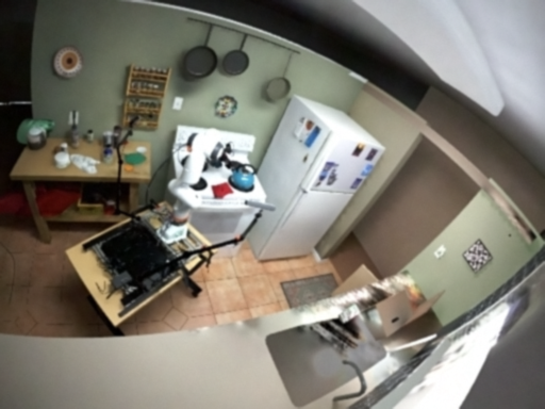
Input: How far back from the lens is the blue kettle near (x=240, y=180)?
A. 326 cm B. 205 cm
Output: B.
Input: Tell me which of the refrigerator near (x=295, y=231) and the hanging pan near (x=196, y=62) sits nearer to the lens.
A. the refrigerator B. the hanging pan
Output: B.
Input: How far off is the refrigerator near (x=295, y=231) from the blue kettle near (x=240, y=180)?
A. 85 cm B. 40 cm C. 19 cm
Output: A.
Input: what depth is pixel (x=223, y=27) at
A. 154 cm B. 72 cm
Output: A.
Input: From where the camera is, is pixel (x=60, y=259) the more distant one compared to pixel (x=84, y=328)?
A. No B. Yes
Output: B.
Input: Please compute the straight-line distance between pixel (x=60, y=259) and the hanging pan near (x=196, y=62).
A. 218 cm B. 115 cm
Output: A.
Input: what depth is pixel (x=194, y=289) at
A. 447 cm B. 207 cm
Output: B.
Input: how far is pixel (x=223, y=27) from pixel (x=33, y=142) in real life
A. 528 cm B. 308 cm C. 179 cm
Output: C.
